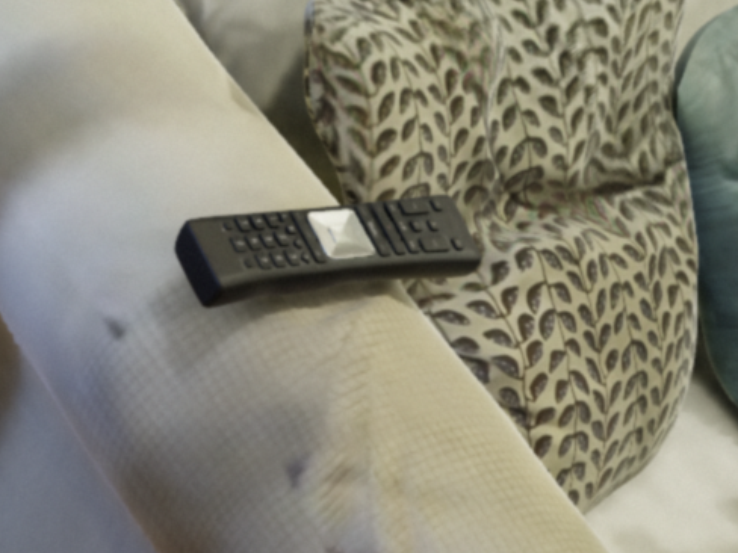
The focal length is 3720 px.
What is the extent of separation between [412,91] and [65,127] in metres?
0.227

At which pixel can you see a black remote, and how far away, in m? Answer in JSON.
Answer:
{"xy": [232, 263], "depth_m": 2.005}

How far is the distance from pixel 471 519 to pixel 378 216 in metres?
0.198

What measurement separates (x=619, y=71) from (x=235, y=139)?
408mm

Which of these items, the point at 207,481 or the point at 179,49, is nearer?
the point at 207,481

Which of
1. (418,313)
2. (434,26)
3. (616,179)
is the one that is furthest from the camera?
(616,179)

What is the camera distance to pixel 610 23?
7.931ft

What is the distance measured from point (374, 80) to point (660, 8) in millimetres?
356

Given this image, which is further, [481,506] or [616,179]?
[616,179]

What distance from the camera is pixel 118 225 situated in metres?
2.081

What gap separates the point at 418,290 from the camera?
7.478 feet

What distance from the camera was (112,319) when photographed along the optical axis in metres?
2.062

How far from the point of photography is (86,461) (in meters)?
2.186

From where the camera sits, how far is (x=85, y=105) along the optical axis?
2.115m

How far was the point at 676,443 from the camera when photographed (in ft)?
8.427

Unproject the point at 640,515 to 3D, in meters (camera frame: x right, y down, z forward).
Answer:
(0.180, 0.159, 2.462)

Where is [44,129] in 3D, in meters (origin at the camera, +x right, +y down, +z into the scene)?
(-0.184, -0.084, 2.117)

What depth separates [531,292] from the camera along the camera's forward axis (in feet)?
7.590
